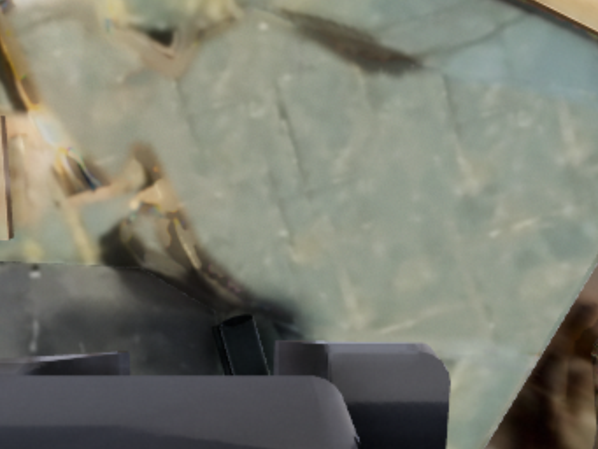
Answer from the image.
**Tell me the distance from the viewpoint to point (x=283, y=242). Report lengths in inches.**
Close to 9.0 inches.

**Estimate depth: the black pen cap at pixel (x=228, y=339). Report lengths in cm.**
Approximately 21.9 centimetres.

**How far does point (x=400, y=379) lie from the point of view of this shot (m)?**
Roughly 0.097 metres from the viewpoint.

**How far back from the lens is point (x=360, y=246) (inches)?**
About 9.1 inches.

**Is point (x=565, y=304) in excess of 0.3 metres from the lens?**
no

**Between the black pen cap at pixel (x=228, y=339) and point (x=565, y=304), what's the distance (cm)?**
It comes to 13.5 centimetres.

